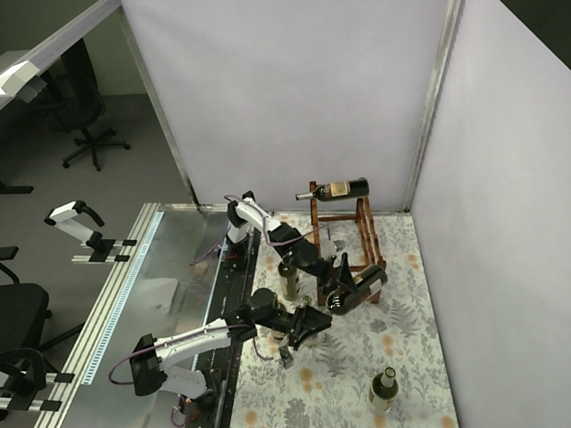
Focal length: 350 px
Of the green wine bottle @ (375, 281) and the brown wooden wine rack @ (359, 213), is the latter farther from the camera? True or false?
Answer: True.
camera distance: the surface at (415, 332) less than the surface at (395, 247)? True or false?
Answer: True.
What's the distance to the surface at (367, 375) from the camera position? Reply in plain English.
Answer: Its depth is about 1.18 metres.
Is the distance from the camera to the surface at (332, 146) smaller than the distance from the camera to the surface at (58, 35)? True or false?
Answer: False.
How far away does the surface at (548, 83) sit from the point where this was shot? Reply in plain English.
Answer: Its depth is about 0.65 metres.
Quick sanity check: the surface at (374, 107) more than 0.7 metres out from the camera? True or false?
Answer: True.
